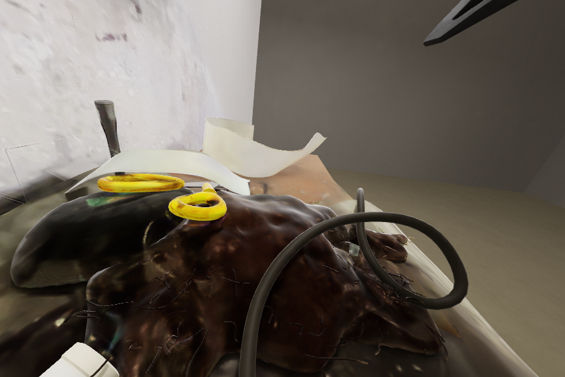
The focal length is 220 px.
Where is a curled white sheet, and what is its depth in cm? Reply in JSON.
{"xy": [221, 142], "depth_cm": 42.4}
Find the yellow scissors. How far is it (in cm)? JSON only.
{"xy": [216, 211], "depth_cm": 17.3}
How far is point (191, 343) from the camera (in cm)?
12.6
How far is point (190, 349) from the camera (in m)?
0.12
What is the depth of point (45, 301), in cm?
15.8
